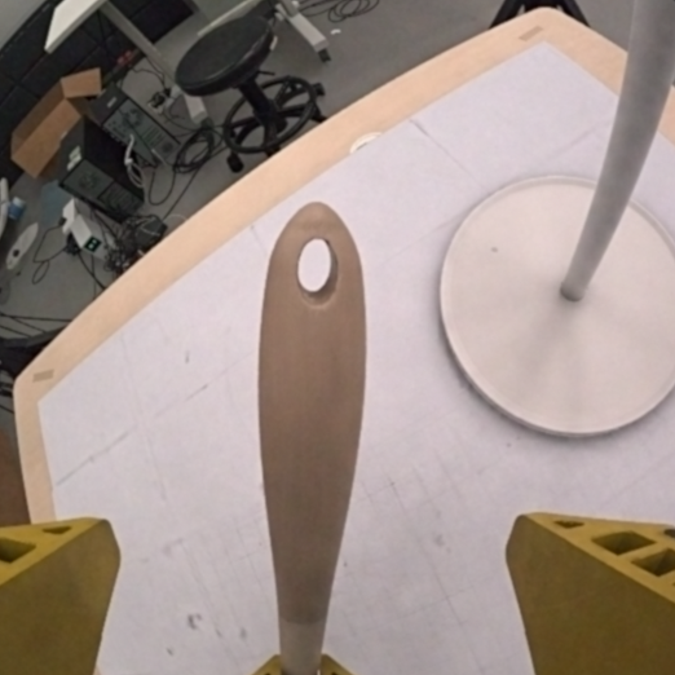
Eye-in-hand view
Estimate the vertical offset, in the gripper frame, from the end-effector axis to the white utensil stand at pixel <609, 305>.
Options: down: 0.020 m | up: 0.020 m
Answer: up: 0.020 m
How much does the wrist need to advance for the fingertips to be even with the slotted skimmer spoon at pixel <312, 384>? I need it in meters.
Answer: 0.014 m
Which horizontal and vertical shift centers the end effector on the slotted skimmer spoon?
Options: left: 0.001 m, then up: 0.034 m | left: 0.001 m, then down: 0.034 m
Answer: left: 0.001 m, then up: 0.034 m
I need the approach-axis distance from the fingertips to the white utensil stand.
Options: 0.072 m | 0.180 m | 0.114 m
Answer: 0.180 m
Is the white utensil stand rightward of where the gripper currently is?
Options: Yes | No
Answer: Yes
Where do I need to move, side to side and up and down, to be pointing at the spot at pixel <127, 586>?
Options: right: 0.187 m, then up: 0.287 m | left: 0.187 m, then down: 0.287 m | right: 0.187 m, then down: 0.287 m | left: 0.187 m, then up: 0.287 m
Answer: left: 0.187 m, then down: 0.287 m
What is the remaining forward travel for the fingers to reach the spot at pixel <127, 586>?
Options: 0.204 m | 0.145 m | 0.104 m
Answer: 0.204 m
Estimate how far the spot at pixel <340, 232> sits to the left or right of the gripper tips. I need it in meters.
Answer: right: 0.005 m
